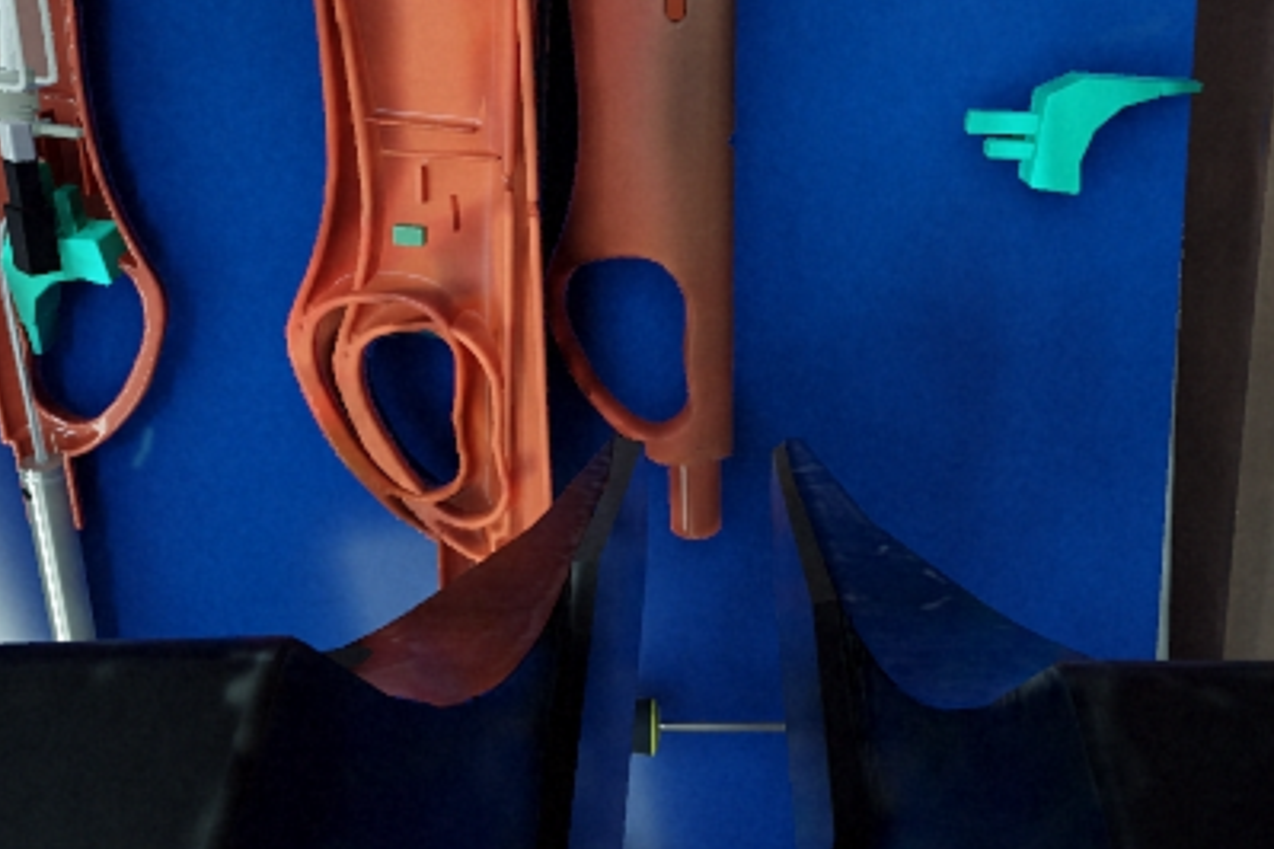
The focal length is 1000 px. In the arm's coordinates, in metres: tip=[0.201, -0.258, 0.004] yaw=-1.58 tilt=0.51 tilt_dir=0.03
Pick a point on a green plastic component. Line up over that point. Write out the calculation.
Green plastic component: at (1048, 132)
Spot straight below the gripper: (710, 283)
Gap right in the image ≈ 0.063 m
Gap up in the image ≈ 0.032 m
Image right, in the arm's axes = (cos(yaw), sin(yaw)) = (cos(-1.58), sin(-1.58)) = (-0.009, -1.000)
Image up, in the arm's axes = (-sin(yaw), cos(yaw)) = (1.000, -0.009)
Move = gap right × image right + gap up × image up = 0.063 × (-0.009, -1.000) + 0.032 × (1.000, -0.009) = (0.031, -0.063) m
Goal = tip + move = (0.201, -0.258) + (0.031, -0.063) = (0.232, -0.321) m
Length of the move = √(0.031² + (-0.063)²) = 0.070 m
Already lined up (within 0.02 m)? 0.070 ≥ 0.02, so no
